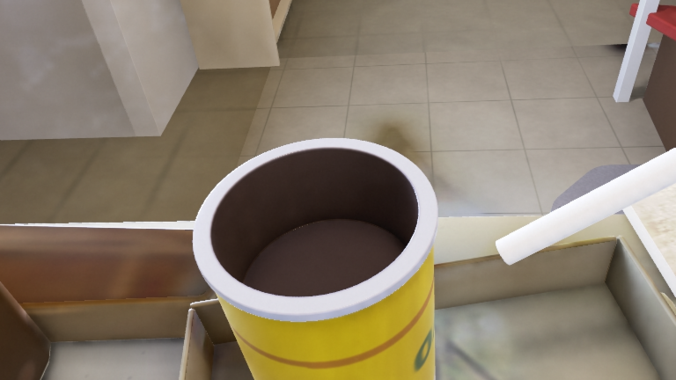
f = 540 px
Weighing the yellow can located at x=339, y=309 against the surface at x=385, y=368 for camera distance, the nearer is the yellow can located at x=339, y=309.
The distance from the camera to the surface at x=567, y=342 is 17 inches.
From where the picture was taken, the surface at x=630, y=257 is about 17 inches away.
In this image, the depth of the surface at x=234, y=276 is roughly 13 inches.
